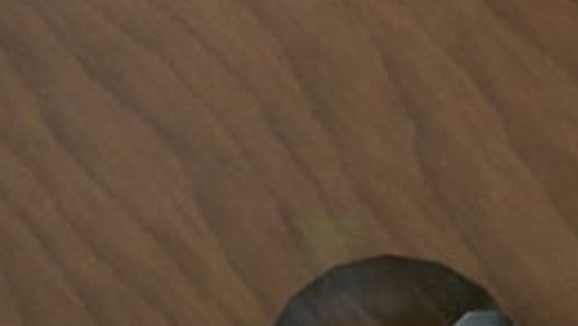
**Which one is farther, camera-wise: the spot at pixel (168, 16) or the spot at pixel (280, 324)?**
The spot at pixel (280, 324).

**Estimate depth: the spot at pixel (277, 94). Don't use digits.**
One hundred two millimetres.

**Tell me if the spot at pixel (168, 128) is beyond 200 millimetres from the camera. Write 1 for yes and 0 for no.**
0

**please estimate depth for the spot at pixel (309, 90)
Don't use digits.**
One hundred one millimetres.

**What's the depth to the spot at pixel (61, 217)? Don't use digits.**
One hundred seven millimetres.

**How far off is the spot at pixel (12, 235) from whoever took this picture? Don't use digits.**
One hundred eight millimetres.

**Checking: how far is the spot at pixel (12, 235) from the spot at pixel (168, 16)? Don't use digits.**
Twenty-four millimetres.

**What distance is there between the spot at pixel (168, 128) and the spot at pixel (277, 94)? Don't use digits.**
Ten millimetres.

